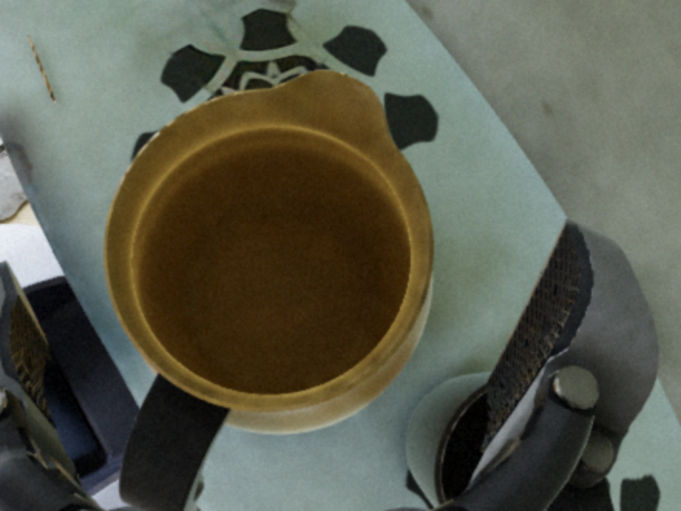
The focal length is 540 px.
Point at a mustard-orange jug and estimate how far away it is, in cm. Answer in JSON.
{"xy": [258, 301], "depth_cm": 27.0}
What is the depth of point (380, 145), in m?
0.16
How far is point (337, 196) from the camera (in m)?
0.27
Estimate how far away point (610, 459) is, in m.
0.08
